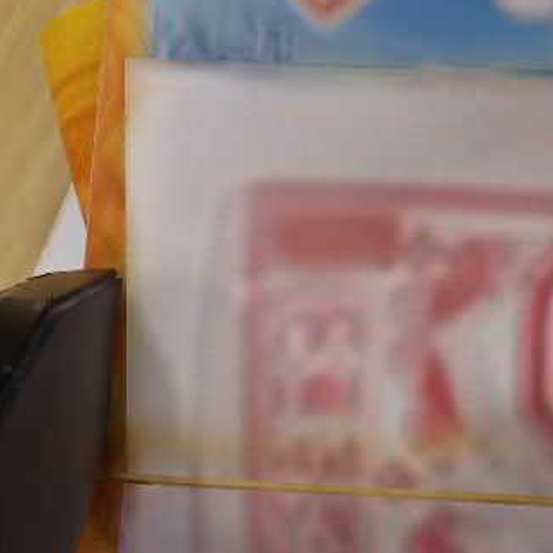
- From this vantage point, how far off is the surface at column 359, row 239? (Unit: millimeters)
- 100 mm.
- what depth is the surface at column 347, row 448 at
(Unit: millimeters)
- 100 mm.
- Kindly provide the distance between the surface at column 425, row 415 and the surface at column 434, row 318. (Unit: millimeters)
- 12 mm.
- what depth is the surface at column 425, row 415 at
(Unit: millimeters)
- 100 mm.
